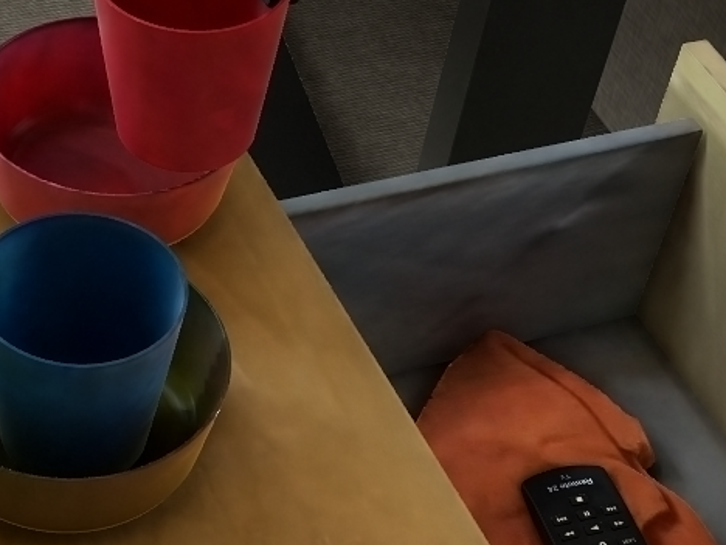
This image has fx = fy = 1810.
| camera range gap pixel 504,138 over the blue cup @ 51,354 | 55 centimetres |
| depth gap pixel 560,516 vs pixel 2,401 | 30 centimetres |
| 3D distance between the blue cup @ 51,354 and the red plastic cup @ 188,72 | 13 centimetres |
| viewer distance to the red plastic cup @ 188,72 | 67 centimetres |
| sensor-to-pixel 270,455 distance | 71 centimetres |
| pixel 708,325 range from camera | 106 centimetres |
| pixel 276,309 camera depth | 77 centimetres |
